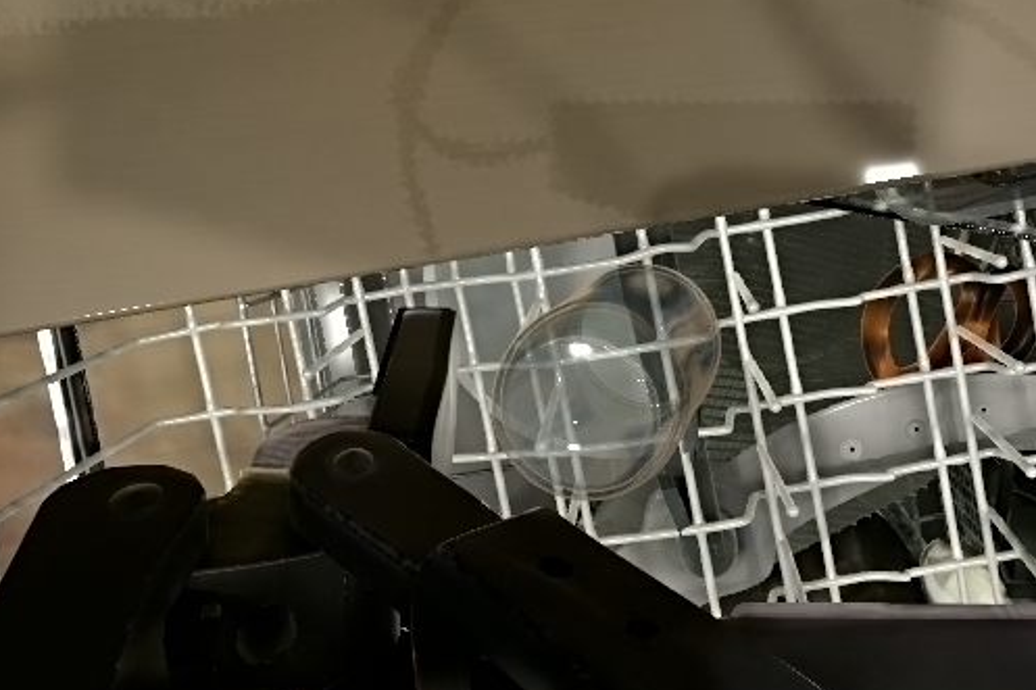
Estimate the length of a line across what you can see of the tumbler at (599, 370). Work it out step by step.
True size ≈ 6.4 cm
Opposite edges: (541, 312), (677, 447)
Size in the image = √((677 − 541)² + (447 − 312)²) = 192 px
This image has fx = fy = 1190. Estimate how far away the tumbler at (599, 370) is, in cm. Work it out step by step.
Depth = focal length × true size / size in the image = 1190 × 6.4 / 192 = 39.7 cm
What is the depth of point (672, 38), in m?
0.213
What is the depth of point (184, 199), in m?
0.220
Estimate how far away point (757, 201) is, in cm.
21.4
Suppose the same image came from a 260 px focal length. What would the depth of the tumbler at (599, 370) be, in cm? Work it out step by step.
Depth = focal length × true size / size in the image = 260 × 6.4 / 192 = 8.7 cm
